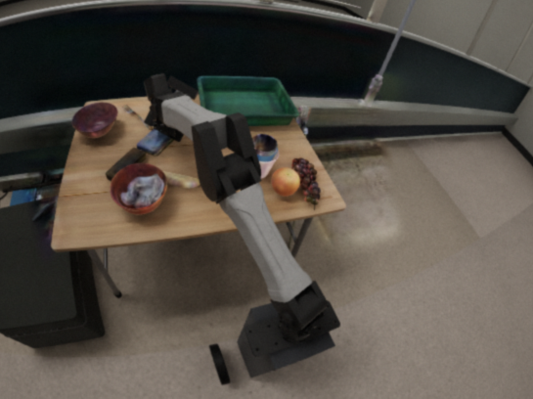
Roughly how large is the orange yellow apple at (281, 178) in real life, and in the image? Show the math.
True size ≈ 7.6 cm
Edge pixels: (274, 171), (295, 191)
Size in the image = √((295 - 274)² + (191 - 171)²) = 29 px
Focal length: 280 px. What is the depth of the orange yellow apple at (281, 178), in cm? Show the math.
Depth = focal length × true size / size in the image = 280 × 7.6 / 29 = 73.4 cm
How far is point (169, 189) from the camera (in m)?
0.67
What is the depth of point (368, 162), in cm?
176.6
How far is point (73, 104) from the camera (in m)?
0.87
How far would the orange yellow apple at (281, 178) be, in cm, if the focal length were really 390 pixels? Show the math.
Depth = focal length × true size / size in the image = 390 × 7.6 / 29 = 102.2 cm
